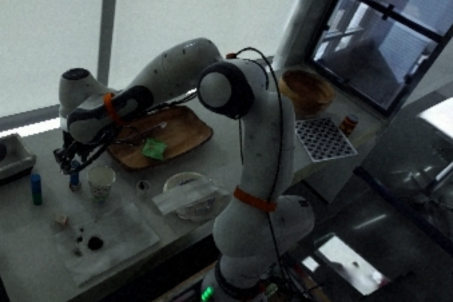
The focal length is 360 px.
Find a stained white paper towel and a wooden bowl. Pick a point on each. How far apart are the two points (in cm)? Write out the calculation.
Stained white paper towel: at (130, 227), depth ≈ 116.8 cm
Wooden bowl: at (309, 92), depth ≈ 201.4 cm
Difference in the image plane ≈ 99.0 cm
Depth difference = 201.4 - 116.8 = 84.6 cm
Distance = √(difference in the image plane² + depth difference²) = √(99.0² + 84.6²) = 130.2 cm
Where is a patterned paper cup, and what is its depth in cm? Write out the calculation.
Position in the image: (103, 175)
Edge pixels: (101, 165), (101, 204)
Span in the image = 204 - 165 = 39 px
Actual span ≈ 12.8 cm
Depth = focal length · actual span / span in the image = 360 · 12.8 / 39 = 118.2 cm
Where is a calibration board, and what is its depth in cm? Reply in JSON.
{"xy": [328, 146], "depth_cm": 172.6}
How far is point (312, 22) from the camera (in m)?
2.150
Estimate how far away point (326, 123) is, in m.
1.850
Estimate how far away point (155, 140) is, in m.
1.453
